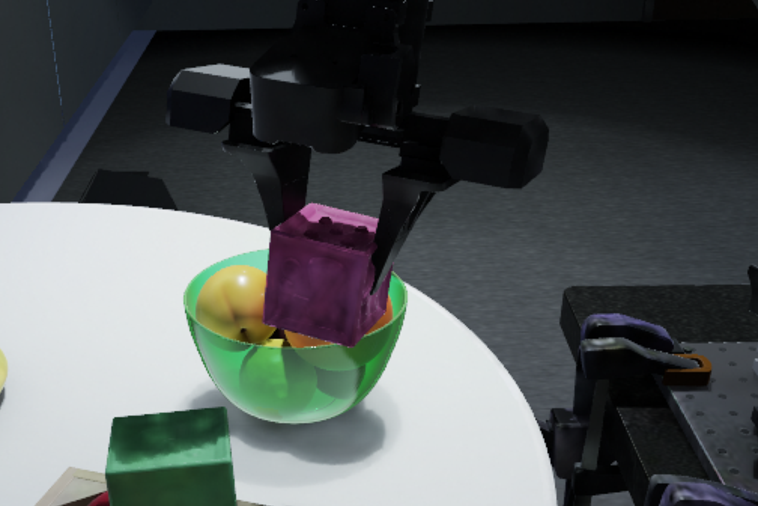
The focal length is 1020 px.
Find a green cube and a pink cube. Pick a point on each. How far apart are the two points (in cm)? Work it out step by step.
Green cube: pixel (146, 470), depth ≈ 43.2 cm
Pink cube: pixel (327, 265), depth ≈ 52.0 cm
Offset in the image plane ≈ 12.7 cm
Depth offset = 52.0 - 43.2 = 8.8 cm
Distance = sqrt(offset in the image plane^2 + depth offset^2) = sqrt(12.7^2 + 8.8^2) = 15.5 cm
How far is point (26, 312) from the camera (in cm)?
86.1
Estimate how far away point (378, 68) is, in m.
0.43
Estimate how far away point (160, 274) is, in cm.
91.8
